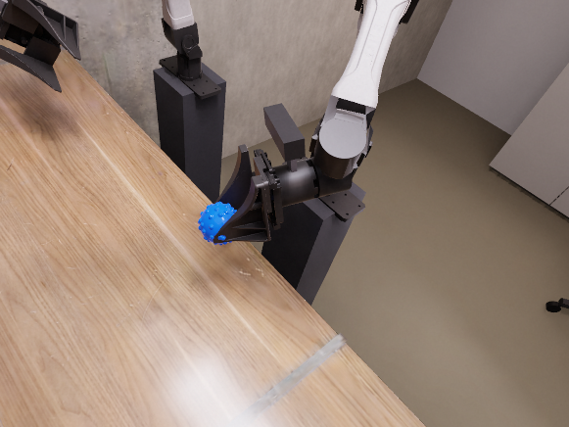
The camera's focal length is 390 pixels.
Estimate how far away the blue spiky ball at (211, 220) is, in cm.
54.4
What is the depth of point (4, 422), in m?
0.501
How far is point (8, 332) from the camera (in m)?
0.571
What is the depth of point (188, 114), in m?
1.031
